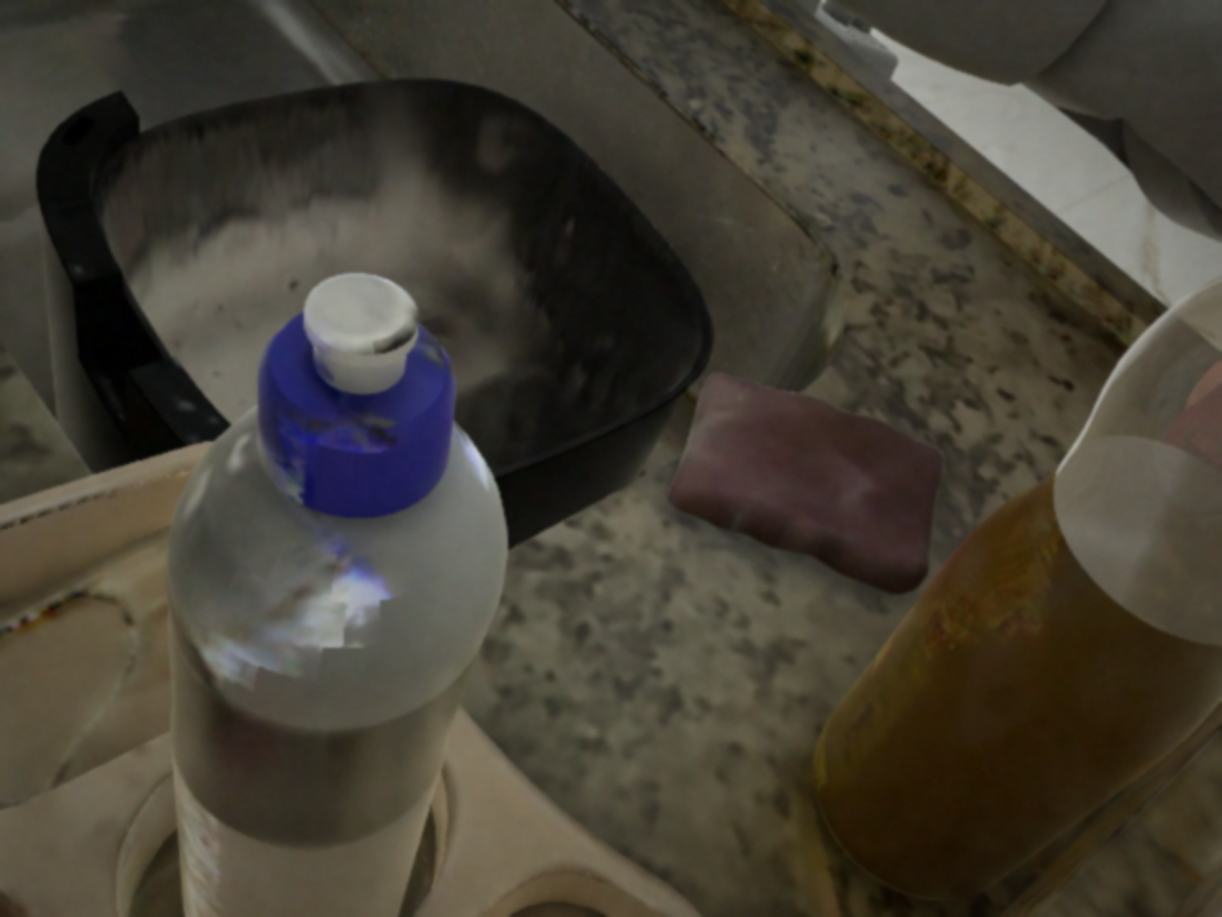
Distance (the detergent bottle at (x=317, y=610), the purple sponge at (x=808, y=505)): 0.281 m
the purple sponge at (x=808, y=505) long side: 0.092 m
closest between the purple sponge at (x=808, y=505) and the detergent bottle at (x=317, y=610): the detergent bottle
